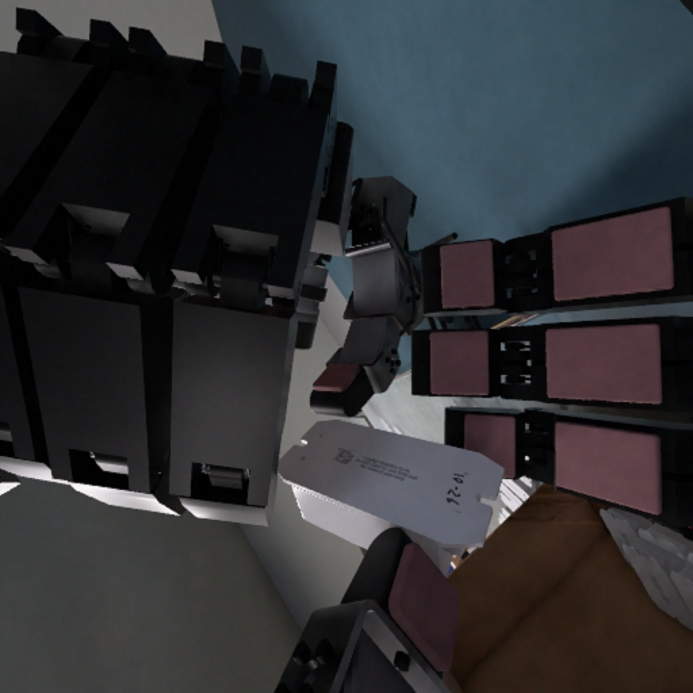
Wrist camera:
Q: Range to the white component near (393, 482)?
A: 4.8 in from the camera.
Q: For pixel (655, 66) and pixel (655, 555), how much farther from the camera is the first?
A: Estimated 15.6 in.
Q: Between pixel (512, 600) and the white component near (393, 482), how far is it?
A: roughly 16.9 in
Q: How far is pixel (496, 200) from where the picture was taken?
A: Close to 50.3 in.
Q: Where along the depth axis is pixel (582, 265), counting from the camera?
A: It's about 4.3 in away.
Q: Tell me the distance between pixel (422, 349) and pixel (496, 200).
A: Roughly 54.1 in.
